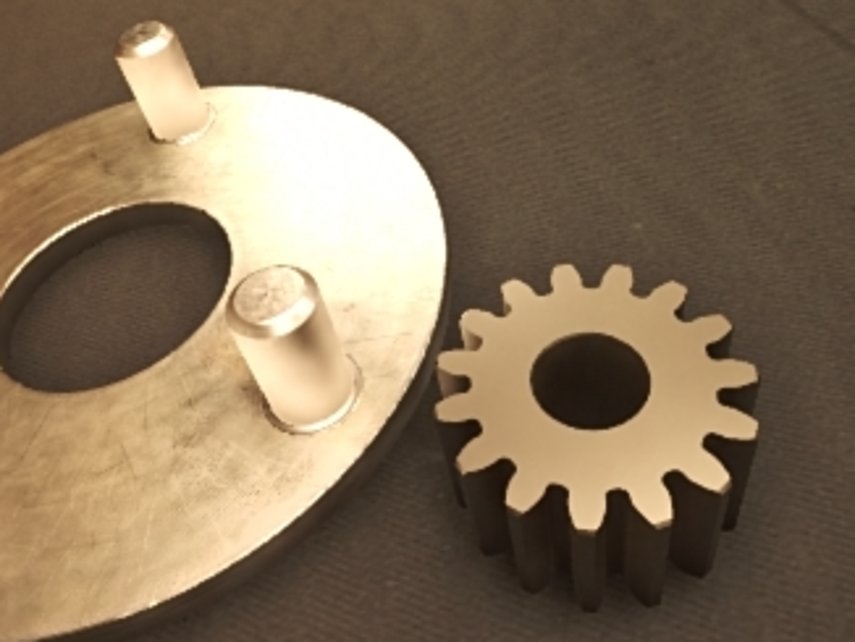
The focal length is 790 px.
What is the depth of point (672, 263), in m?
0.149
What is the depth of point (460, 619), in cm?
11.2
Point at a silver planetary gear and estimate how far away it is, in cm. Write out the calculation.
Pixel: (649, 404)
Edge pixels: (596, 288), (596, 613)
Size in the image = 613 − 288 = 325 px
Real size ≈ 4.4 cm
Depth = focal length × real size / size in the image = 790 × 4.4 / 325 = 10.7 cm
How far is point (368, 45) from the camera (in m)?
0.223
